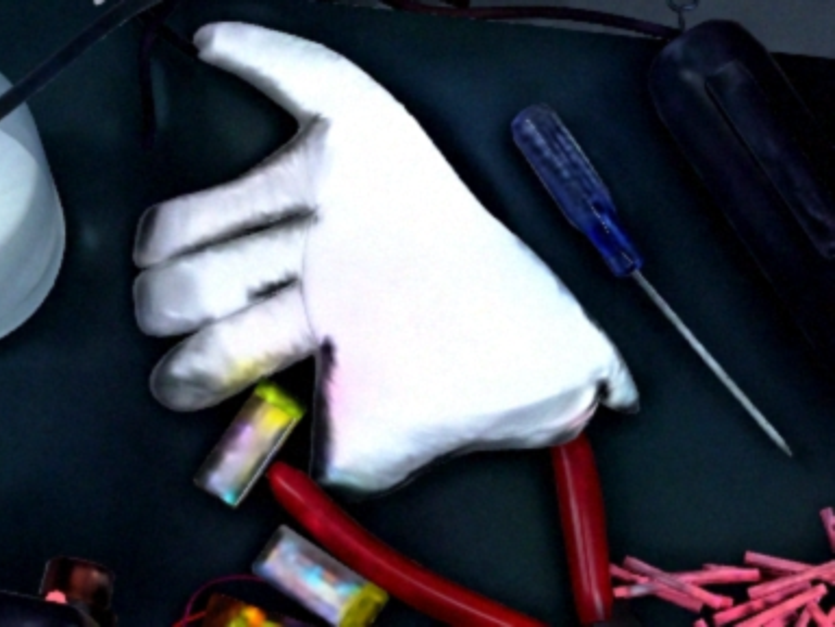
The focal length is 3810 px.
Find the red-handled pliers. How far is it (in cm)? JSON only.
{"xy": [446, 601], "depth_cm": 101.5}
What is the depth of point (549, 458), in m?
1.037
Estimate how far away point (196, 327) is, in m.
1.043
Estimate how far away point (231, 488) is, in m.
1.032
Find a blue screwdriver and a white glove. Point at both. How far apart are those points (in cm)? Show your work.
Blue screwdriver: pixel (540, 125), depth ≈ 104.6 cm
White glove: pixel (381, 236), depth ≈ 104.4 cm
Offset in the image plane ≈ 5.3 cm
Depth offset = 104.6 - 104.4 = 0.2 cm
Straight-line distance = sqrt(offset in the image plane^2 + depth offset^2) = sqrt(5.3^2 + 0.2^2) = 5.3 cm
